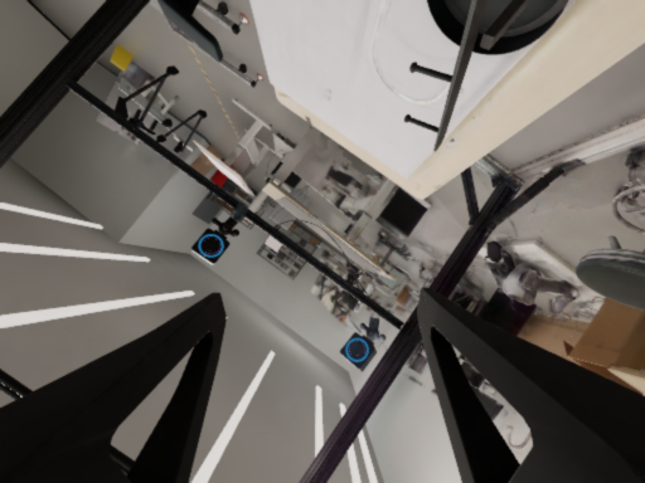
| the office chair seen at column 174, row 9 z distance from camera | 786 millimetres |
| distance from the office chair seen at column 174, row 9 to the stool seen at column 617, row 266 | 1484 millimetres |
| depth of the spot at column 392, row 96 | 598 millimetres |
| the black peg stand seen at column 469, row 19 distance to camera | 186 millimetres |
